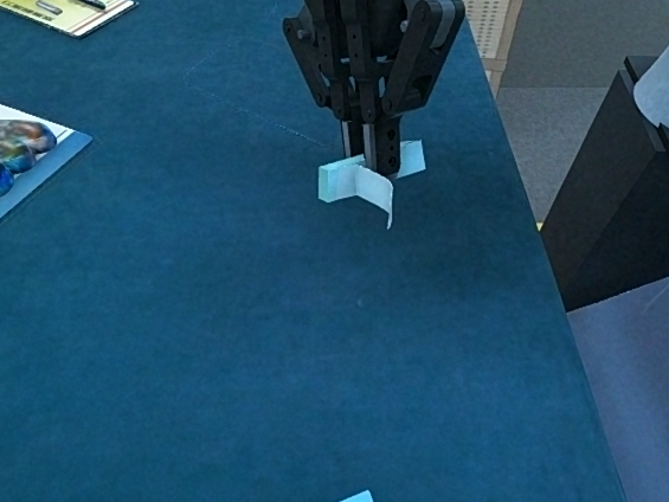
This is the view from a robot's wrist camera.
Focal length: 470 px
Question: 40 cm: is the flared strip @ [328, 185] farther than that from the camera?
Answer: no

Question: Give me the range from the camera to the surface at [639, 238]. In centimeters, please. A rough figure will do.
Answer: It's 55 cm away.

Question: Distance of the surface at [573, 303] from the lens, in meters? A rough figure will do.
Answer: 0.68 m.

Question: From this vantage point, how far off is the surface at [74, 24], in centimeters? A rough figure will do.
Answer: Maybe 62 cm.

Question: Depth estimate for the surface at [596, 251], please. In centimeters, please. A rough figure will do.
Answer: About 58 cm from the camera.

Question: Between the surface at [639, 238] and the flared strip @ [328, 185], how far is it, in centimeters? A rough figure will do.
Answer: 47 cm or so.

